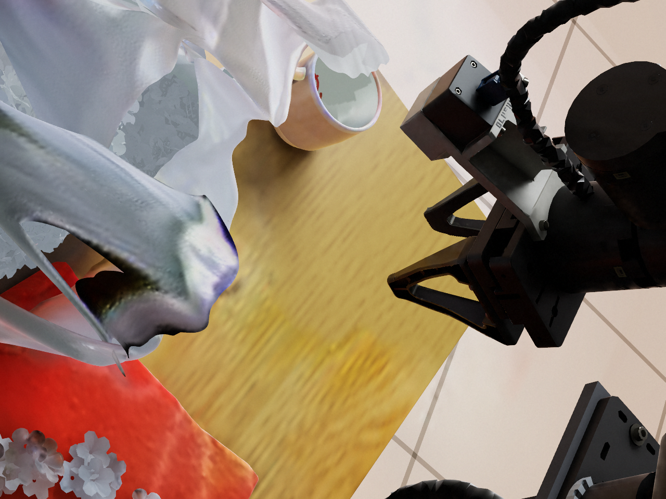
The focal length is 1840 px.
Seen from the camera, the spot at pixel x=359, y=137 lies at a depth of 1223 millimeters.
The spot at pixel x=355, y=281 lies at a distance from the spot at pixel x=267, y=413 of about 124 millimeters.
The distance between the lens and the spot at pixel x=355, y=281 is 1187 millimeters.
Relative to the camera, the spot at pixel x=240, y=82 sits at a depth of 941 millimeters.
